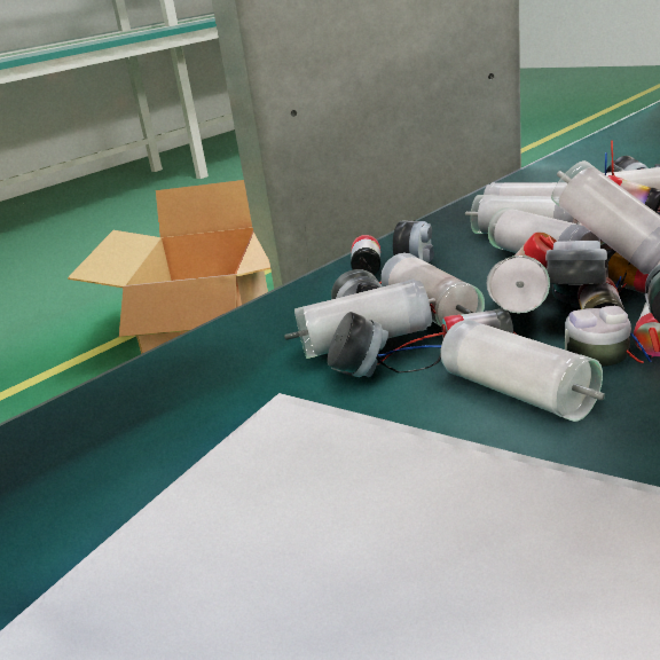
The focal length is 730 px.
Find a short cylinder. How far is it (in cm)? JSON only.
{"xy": [610, 340], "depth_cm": 25.1}
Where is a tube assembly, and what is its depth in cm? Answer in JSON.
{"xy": [316, 331], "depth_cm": 28.0}
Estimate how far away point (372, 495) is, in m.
0.21
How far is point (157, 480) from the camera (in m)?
0.23
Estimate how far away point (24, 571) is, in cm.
20.6
